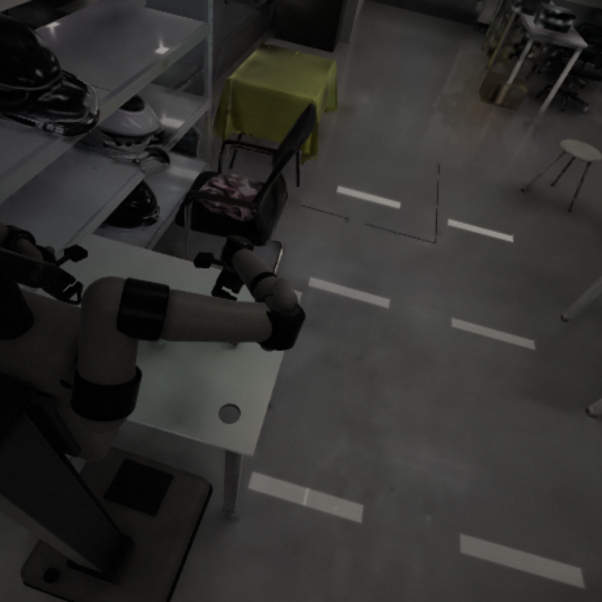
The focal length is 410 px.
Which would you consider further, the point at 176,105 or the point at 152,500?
the point at 176,105

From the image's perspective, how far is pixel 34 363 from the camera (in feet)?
1.912

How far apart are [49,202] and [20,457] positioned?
4.607 ft

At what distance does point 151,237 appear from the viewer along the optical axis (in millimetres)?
2337

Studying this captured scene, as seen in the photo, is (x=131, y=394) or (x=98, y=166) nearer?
(x=131, y=394)

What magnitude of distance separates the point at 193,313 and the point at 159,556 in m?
1.170

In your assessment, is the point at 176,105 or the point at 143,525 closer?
the point at 143,525

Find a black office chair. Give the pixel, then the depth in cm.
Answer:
[268, 215], 211.8 cm

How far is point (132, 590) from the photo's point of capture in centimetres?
127.4

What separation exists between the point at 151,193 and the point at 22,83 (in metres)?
1.029

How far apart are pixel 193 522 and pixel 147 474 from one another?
0.244m

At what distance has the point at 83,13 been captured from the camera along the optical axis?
6.847 ft

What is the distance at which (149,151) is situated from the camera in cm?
203.4

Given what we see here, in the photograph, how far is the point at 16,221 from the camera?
1591 mm

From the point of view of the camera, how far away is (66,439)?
0.733m

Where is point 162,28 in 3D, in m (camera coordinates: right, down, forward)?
(-0.723, -1.416, 2.131)

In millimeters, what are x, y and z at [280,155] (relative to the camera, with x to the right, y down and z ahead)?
(-114, -768, 2171)

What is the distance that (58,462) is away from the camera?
0.748 meters
